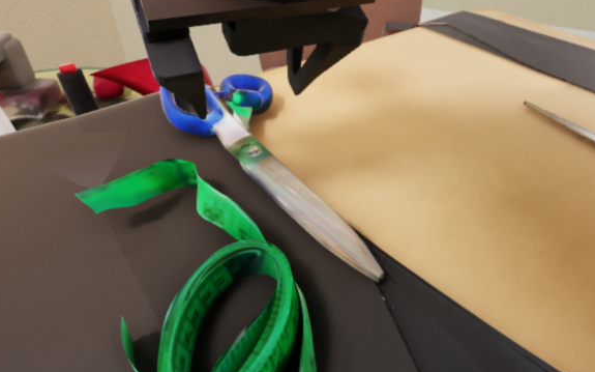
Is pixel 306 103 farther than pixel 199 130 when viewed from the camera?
Yes

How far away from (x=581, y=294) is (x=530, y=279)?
0.97 inches

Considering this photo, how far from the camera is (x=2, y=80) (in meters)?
0.808

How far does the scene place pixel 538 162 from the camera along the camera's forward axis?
0.291 metres

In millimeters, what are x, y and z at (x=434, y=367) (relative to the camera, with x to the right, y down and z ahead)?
(57, 74, 179)

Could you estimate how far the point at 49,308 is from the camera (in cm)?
21.5

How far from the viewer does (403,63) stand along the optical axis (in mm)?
429

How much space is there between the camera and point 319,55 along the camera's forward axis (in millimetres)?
237

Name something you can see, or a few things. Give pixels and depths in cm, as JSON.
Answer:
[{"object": "coiled green ribbon", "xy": [187, 318], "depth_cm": 19.0}]

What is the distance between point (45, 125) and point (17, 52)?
0.576 meters

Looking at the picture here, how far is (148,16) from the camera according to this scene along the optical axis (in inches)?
6.77

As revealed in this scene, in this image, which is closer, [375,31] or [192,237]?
[192,237]

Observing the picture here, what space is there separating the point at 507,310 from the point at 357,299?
0.074 metres

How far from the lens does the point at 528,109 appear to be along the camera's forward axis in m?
0.349

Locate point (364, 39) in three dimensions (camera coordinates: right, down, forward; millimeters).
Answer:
(208, -445, 1266)

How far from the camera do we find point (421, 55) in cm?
44.4

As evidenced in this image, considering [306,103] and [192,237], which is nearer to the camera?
[192,237]
